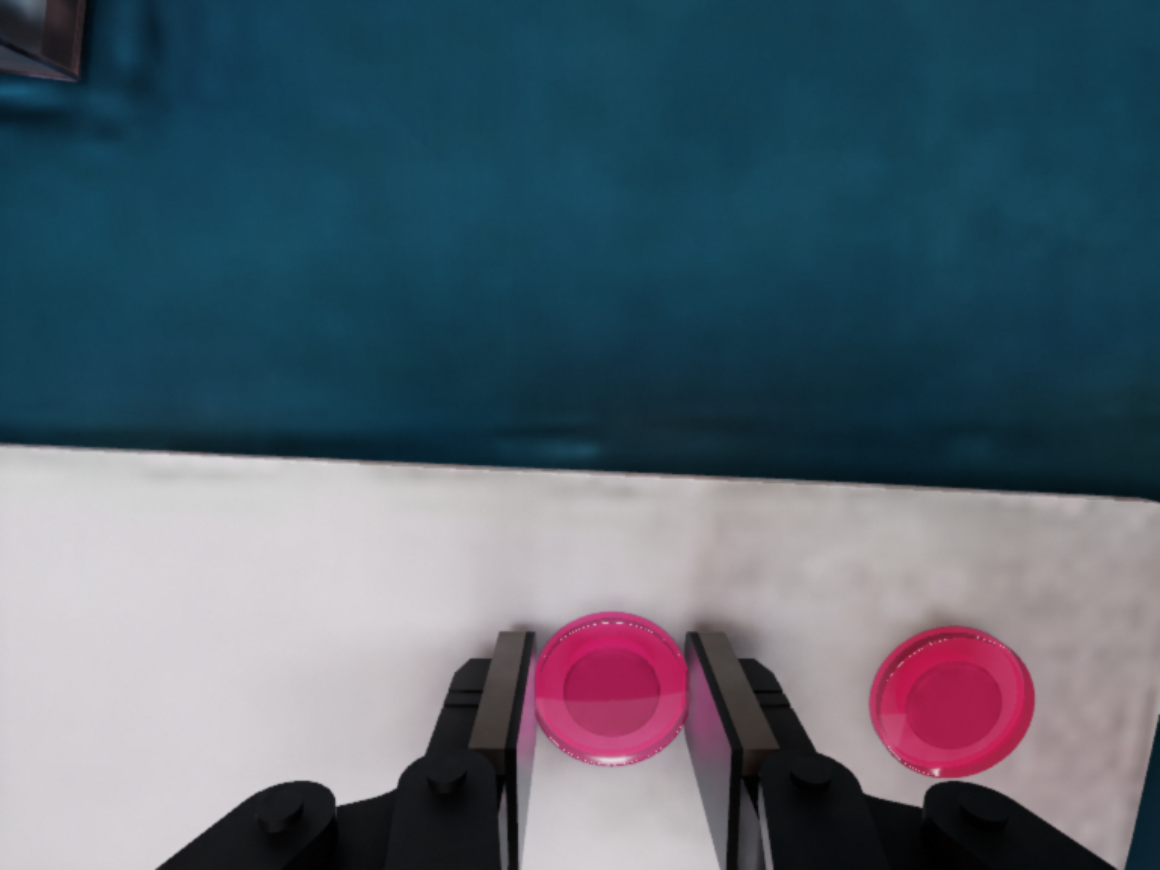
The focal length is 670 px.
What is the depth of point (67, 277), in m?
0.120
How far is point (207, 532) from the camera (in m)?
0.125
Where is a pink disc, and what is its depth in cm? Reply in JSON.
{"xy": [597, 678], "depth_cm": 12.2}
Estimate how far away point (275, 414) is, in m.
0.125
